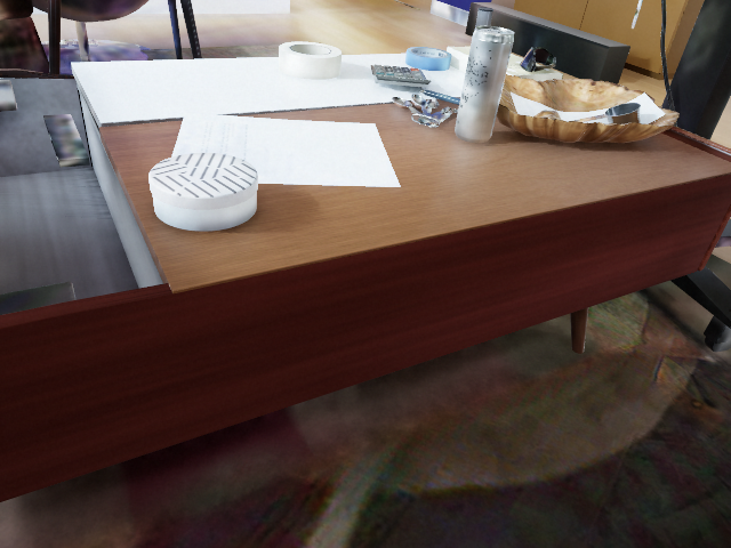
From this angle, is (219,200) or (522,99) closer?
(219,200)

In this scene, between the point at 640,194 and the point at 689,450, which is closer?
the point at 640,194

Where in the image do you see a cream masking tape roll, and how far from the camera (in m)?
[308,64], 1.012 m

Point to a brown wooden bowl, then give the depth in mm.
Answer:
(589, 90), 1007 mm

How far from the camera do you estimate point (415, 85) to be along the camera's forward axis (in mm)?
1026

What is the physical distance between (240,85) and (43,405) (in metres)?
0.643

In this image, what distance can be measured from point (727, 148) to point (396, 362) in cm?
64.8

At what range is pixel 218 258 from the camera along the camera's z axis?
532 mm

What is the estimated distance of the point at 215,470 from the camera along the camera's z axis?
0.807 m

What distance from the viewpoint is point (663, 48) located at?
1.099 m

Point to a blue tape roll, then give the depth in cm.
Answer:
[435, 62], 115.8 cm

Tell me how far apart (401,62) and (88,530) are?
3.293 ft

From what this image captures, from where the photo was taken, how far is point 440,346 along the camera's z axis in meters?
0.725

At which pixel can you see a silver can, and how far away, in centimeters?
[480, 87], 80.0 centimeters

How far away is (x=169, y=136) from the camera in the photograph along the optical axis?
29.88 inches

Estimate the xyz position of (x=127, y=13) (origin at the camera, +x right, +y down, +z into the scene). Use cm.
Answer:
(-88.0, -96.5, 210.6)

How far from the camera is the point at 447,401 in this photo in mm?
961

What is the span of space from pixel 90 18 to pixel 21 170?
1329mm

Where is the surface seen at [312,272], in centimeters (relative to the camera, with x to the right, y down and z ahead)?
(-5.1, -0.2, 55.1)

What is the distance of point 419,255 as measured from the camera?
0.613 meters

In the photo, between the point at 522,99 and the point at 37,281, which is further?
the point at 522,99

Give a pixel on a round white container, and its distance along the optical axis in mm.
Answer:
(176, 218), 562 mm

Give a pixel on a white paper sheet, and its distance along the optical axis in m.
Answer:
[337,152], 0.768 m
